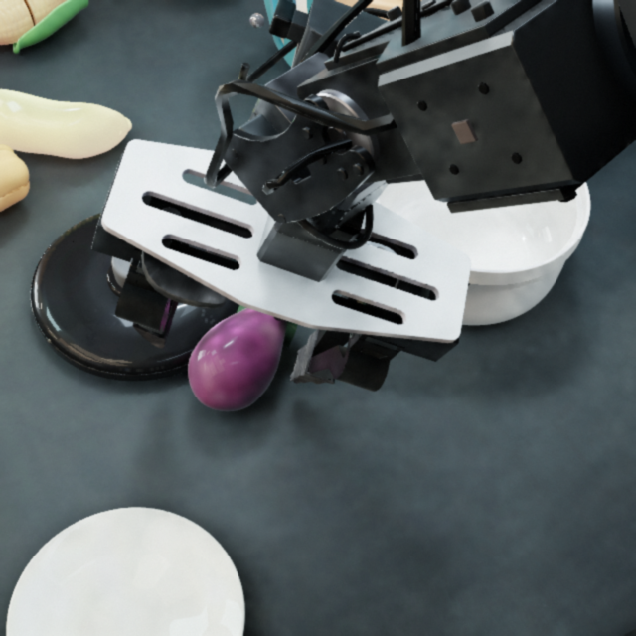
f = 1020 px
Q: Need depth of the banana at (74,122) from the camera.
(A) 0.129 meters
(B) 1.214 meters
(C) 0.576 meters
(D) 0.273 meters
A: C
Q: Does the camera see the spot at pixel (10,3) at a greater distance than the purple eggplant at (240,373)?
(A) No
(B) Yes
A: B
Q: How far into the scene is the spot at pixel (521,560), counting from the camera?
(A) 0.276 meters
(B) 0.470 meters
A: B
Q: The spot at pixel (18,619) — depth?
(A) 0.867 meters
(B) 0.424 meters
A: B
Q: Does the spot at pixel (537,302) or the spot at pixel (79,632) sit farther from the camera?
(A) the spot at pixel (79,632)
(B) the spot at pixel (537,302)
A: B
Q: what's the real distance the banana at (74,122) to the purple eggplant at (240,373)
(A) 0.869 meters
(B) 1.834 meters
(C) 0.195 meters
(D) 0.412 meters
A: C
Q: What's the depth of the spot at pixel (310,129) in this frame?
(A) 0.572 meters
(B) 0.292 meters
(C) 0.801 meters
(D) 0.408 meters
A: B
